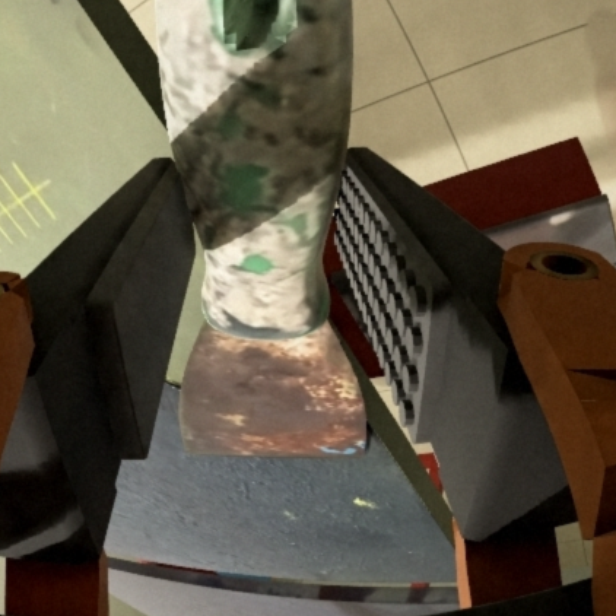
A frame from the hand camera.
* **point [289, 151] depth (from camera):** 8.5 cm
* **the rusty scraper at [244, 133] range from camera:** 8.2 cm
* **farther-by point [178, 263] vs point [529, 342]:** 5.4 cm
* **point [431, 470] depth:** 168.0 cm
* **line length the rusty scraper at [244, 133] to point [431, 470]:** 174.0 cm
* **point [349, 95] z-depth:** 8.3 cm
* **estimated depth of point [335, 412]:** 18.0 cm
